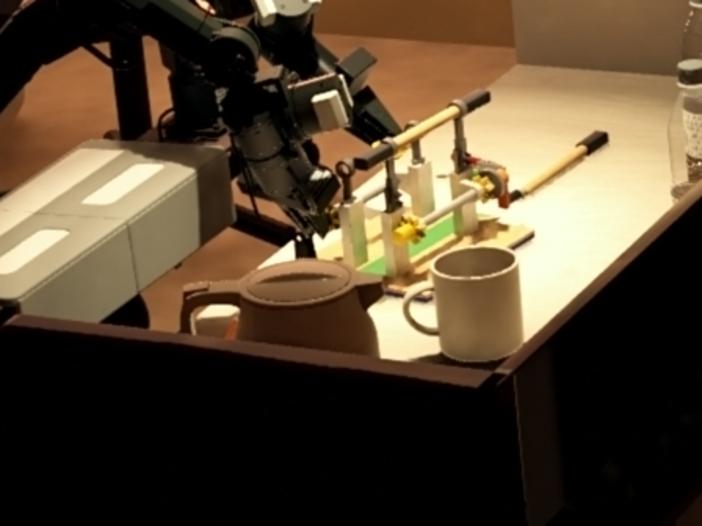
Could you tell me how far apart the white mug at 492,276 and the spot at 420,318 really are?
Roughly 0.18 metres in a straight line.

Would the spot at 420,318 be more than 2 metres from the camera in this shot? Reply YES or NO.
YES.

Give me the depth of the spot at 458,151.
4.46 metres, roughly.

